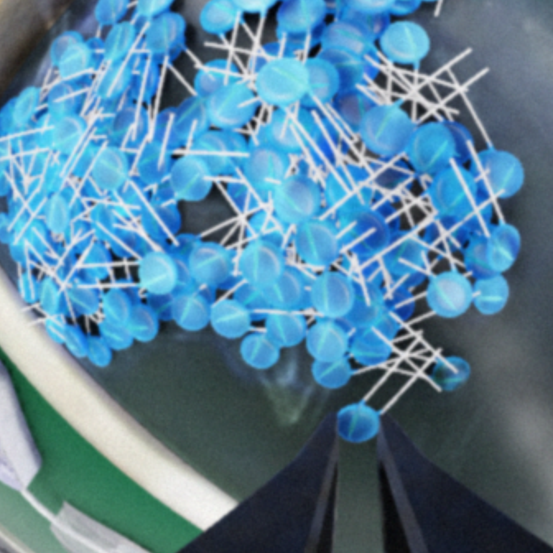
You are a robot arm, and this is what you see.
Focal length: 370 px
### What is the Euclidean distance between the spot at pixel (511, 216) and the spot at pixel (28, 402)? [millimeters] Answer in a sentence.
The direct distance between the spot at pixel (511, 216) and the spot at pixel (28, 402) works out to 262 millimetres.

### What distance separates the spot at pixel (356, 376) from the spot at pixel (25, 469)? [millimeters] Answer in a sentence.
distance from the spot at pixel (356, 376) to the spot at pixel (25, 469) is roughly 228 millimetres

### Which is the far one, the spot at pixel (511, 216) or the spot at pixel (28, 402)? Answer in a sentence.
As for the spot at pixel (511, 216) and the spot at pixel (28, 402), the farther away is the spot at pixel (28, 402).

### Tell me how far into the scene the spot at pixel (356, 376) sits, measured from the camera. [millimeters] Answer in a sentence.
The spot at pixel (356, 376) has a depth from the camera of 124 millimetres.

